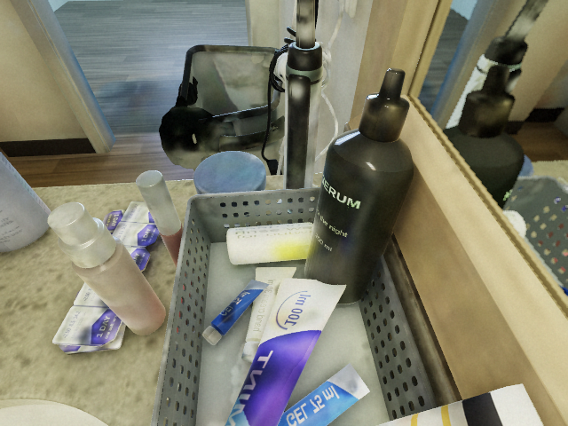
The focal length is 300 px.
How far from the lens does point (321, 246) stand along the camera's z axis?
0.222 m

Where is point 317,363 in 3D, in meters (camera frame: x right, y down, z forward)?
(0.025, 0.112, 0.226)

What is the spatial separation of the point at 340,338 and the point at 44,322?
24.0 cm

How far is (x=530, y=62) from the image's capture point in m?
0.116

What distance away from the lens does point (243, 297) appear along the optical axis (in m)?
0.246

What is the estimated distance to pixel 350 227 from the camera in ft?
0.643

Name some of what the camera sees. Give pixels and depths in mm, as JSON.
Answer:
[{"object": "black bottle", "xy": [361, 179], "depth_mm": 174}, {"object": "electric toothbrush", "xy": [303, 98], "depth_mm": 208}, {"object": "white bottle", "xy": [277, 237], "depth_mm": 266}, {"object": "small bottle", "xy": [134, 309], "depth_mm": 209}]

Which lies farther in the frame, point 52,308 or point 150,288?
point 52,308

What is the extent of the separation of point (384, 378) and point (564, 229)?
0.165 metres

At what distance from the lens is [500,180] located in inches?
5.26

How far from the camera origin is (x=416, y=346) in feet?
0.589

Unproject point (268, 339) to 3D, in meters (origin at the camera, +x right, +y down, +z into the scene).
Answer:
(-0.011, 0.087, 0.208)

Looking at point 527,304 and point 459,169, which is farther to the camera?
point 459,169

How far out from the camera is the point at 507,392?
11.2cm

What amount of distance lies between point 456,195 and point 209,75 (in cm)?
112.3

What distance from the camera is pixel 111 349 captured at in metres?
0.229

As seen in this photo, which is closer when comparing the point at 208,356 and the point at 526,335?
the point at 526,335

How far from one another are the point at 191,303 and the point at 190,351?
0.105ft
